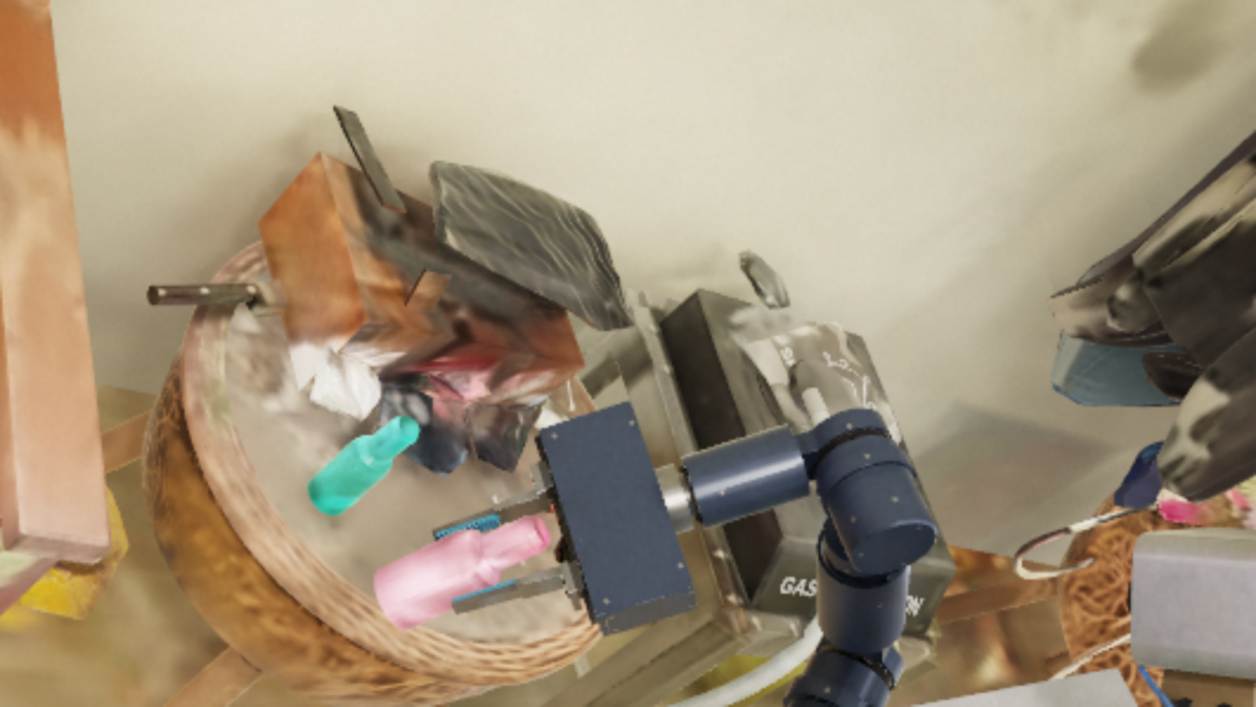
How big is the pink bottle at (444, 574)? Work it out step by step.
True size: about 11.2 cm
Endpoints: (381, 606), (512, 541)
Apparent size = sqrt((512 - 381)^2 + (606 - 541)^2) = 146 px
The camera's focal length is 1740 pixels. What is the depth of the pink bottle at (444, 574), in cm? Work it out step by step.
Depth = focal length * true size / apparent size = 1740 * 11.2 / 146 = 133.5 cm
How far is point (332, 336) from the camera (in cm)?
162.0
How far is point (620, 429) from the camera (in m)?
1.306
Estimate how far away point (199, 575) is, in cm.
162.7
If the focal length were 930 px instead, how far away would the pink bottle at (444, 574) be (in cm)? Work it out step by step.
Depth = focal length * true size / apparent size = 930 * 11.2 / 146 = 71.3 cm
